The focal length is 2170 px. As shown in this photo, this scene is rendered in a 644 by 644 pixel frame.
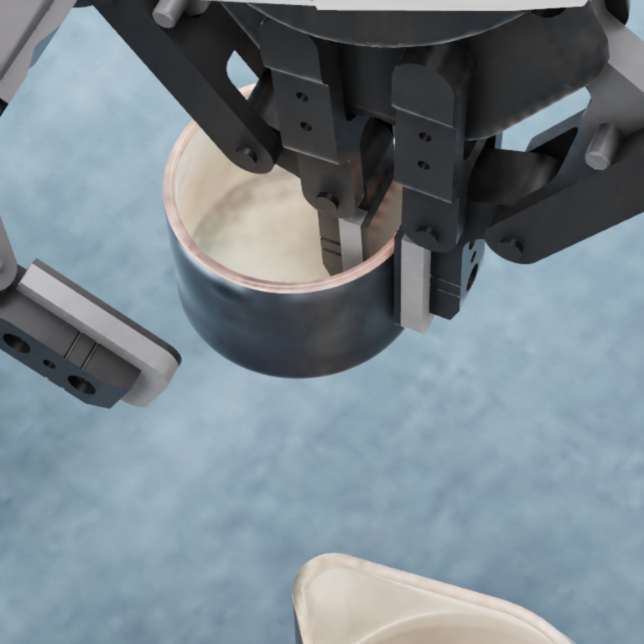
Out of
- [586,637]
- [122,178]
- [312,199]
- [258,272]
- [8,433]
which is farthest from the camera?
[122,178]

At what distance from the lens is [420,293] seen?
460 millimetres

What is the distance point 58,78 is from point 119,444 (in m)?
0.13

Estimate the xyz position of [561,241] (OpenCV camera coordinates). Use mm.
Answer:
(46, -16, 420)

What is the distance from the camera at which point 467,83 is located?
39.0 centimetres

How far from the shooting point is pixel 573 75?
379mm

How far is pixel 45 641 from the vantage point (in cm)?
57.2

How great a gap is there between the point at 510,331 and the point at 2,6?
210mm

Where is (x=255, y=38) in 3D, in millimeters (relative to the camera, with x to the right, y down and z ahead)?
(-13, -54, 411)

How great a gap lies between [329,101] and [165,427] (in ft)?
0.71

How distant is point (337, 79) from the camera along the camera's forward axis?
1.330ft

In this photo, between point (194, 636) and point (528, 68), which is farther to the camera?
point (194, 636)

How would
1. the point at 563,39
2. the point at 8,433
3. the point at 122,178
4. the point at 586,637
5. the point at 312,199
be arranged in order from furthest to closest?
the point at 122,178 → the point at 8,433 → the point at 586,637 → the point at 312,199 → the point at 563,39

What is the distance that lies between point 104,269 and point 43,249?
0.02m

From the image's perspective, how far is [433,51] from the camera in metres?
0.38

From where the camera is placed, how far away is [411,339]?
618 mm

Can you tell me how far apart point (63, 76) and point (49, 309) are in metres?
0.24

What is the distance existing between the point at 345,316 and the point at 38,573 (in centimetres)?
16.0

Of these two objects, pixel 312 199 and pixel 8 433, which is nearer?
pixel 312 199

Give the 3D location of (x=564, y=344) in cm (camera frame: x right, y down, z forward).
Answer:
(6.9, 0.6, 61.5)

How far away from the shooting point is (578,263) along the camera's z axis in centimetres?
62.9

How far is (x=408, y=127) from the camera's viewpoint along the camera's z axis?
1.319ft
